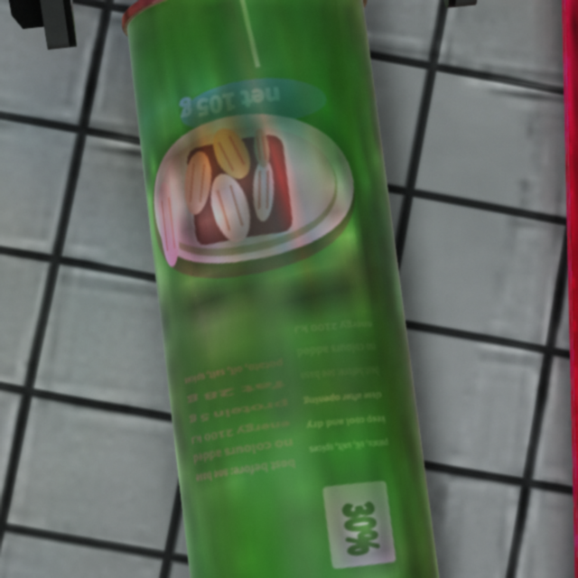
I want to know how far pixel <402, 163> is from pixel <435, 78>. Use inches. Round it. About 1 inch.
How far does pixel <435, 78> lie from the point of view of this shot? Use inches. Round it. I'd say 23 inches.
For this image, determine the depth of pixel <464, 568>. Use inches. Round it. Roughly 23 inches.
